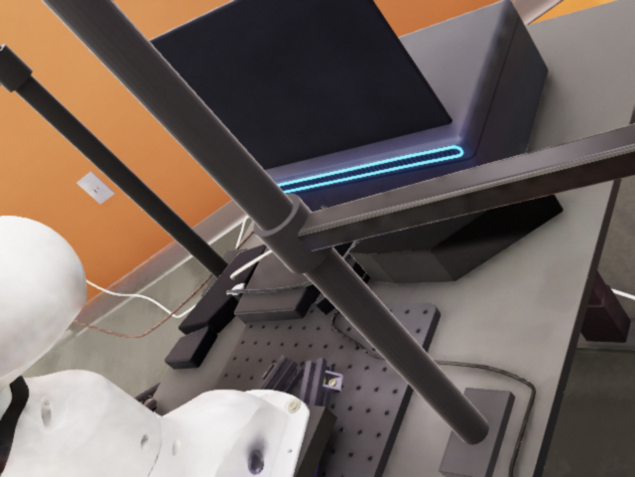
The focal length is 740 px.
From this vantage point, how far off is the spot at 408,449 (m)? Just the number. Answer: 0.74
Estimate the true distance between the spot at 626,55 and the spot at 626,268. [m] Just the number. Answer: 0.83
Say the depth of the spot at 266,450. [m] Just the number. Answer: 0.74
